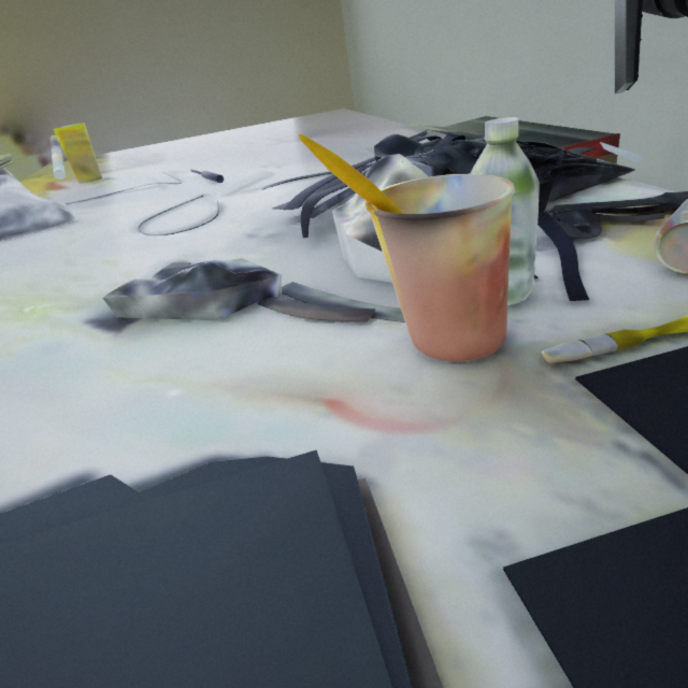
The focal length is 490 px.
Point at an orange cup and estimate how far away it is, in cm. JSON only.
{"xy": [444, 218], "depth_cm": 34.2}
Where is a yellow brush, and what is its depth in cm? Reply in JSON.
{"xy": [628, 342], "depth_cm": 39.3}
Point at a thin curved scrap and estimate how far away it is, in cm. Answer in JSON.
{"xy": [303, 297], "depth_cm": 58.0}
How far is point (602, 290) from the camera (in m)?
0.489
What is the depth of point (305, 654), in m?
0.208
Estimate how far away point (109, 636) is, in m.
0.228
